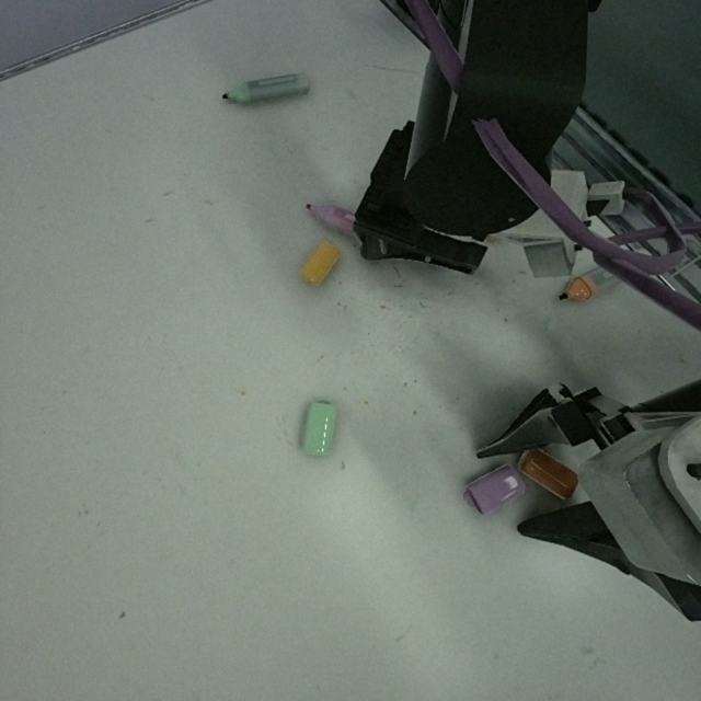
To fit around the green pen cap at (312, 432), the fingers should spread 2.3 cm.
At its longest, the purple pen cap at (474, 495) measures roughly 4.8 cm.
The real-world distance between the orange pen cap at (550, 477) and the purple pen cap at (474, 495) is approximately 6.2 cm.
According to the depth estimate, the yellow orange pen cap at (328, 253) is 32.1 cm from the camera.
